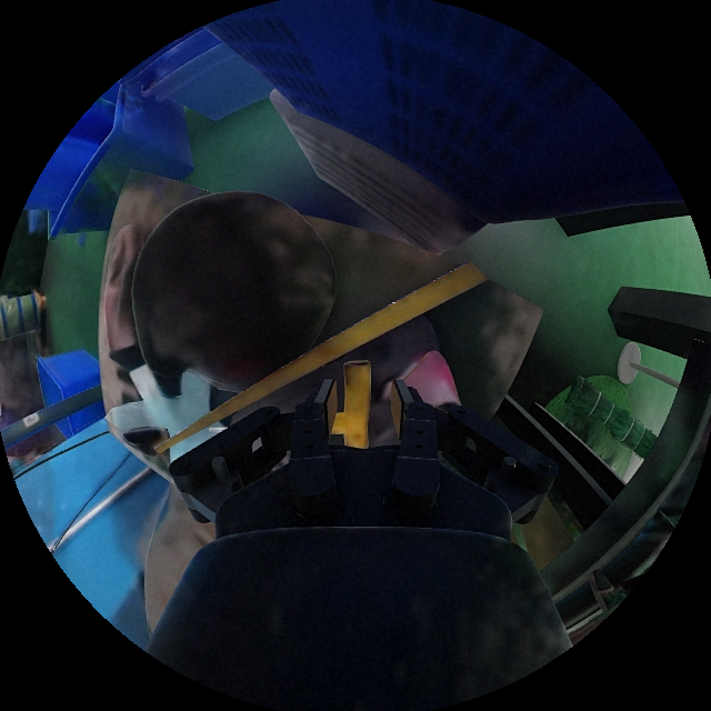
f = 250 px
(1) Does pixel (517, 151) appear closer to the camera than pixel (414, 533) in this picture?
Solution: no
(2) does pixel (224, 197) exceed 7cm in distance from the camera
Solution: yes
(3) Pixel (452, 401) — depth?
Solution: 16.6cm
